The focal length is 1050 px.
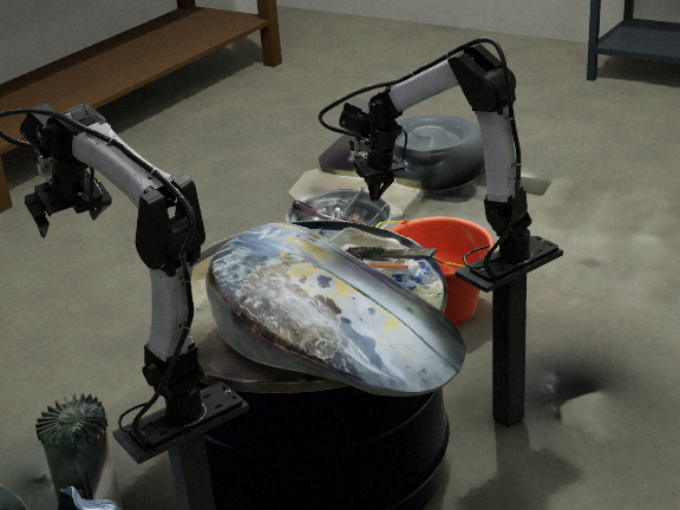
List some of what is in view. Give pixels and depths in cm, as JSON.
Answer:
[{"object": "wire brush", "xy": [403, 253], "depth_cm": 220.0}, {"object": "large smooth oval panel", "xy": [289, 315], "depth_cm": 189.3}]

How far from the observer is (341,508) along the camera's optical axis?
6.778 ft

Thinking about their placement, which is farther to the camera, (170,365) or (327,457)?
(327,457)

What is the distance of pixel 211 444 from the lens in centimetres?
206.2

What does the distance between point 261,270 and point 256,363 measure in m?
0.179

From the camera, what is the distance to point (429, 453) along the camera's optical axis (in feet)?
7.103

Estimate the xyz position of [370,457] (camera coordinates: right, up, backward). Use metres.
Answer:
(0.058, -0.390, -2.030)

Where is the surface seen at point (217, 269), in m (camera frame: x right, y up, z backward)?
(-0.232, -0.028, -1.983)

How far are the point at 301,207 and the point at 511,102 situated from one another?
3.630 feet

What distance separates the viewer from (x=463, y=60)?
203.8cm

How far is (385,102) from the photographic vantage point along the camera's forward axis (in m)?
2.200

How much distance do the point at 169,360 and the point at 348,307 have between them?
0.369m

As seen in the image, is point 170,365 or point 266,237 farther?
point 266,237

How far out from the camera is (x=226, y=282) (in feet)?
6.396

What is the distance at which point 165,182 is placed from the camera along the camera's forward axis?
1570 mm

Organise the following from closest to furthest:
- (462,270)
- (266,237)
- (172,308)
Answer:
(172,308)
(266,237)
(462,270)

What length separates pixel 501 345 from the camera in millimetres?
2322

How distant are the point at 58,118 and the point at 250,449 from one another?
745 mm
